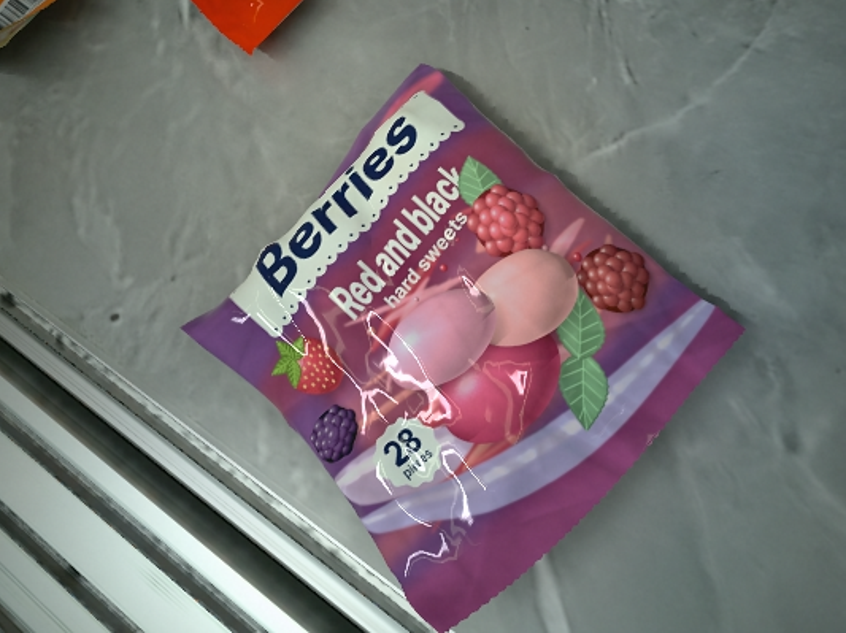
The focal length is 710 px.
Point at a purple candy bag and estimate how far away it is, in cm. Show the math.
Position in the image: (429, 340)
Edge pixels: (300, 217), (606, 493)
Apparent size = √((606 − 300)² + (493 − 217)²) = 412 px
True size ≈ 13.5 cm
Distance = focal length × true size / apparent size = 710 × 13.5 / 412 = 23.3 cm
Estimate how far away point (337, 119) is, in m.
0.296
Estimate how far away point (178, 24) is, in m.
0.326
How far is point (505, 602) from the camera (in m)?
0.242
